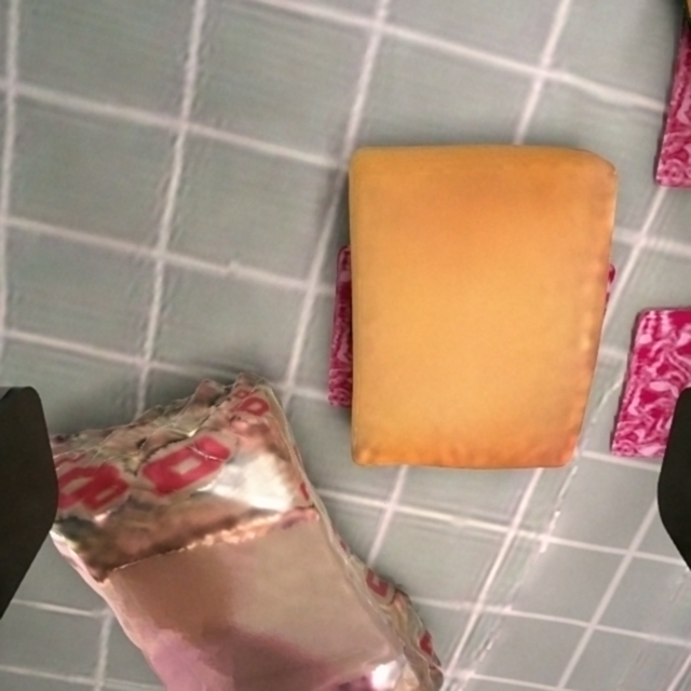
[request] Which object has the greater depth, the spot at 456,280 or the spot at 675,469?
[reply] spot at 456,280
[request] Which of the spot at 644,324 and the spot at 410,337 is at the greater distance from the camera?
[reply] spot at 644,324
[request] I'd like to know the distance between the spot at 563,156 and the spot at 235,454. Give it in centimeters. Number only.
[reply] 12.3
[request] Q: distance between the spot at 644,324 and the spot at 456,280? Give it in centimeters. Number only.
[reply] 7.7
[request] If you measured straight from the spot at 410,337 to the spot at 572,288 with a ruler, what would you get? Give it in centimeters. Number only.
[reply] 4.6
